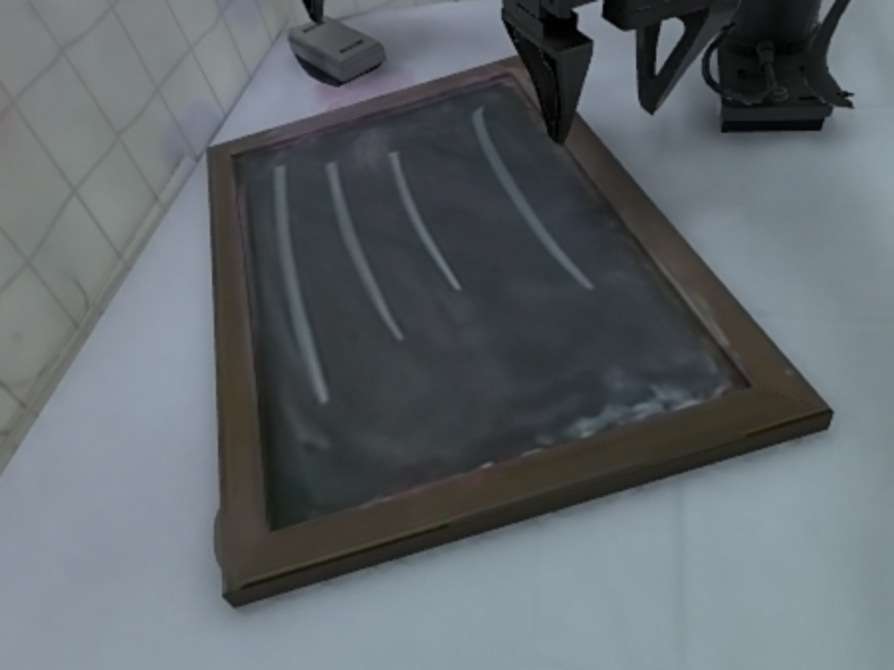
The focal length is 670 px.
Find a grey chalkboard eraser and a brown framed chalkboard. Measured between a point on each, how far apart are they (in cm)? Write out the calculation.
Grey chalkboard eraser: at (345, 50), depth ≈ 64.1 cm
Brown framed chalkboard: at (589, 355), depth ≈ 36.2 cm
Difference in the image plane ≈ 31.2 cm
Depth difference = 64.1 − 36.2 = 27.9 cm
Distance = √(difference in the image plane² + depth difference²) = √(31.2² + 27.9²) = 41.9 cm
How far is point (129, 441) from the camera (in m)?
0.401
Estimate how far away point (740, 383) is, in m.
0.333
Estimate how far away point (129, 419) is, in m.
0.413
